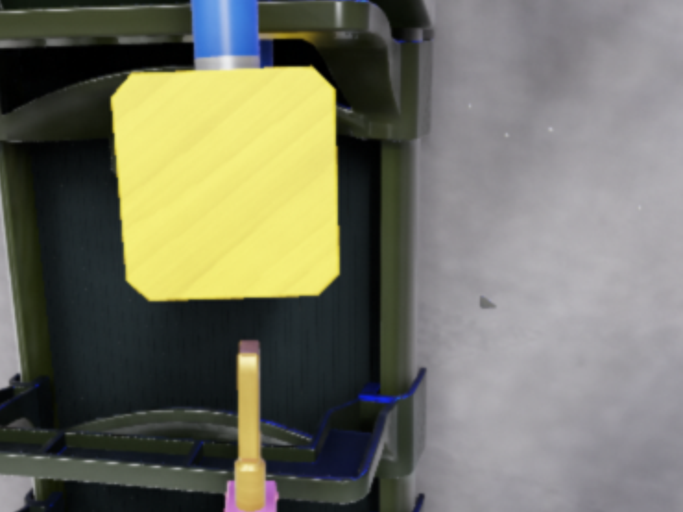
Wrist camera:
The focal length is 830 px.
What's the actual width across the yellow block? In inches, please.
Maybe 1.0 in.
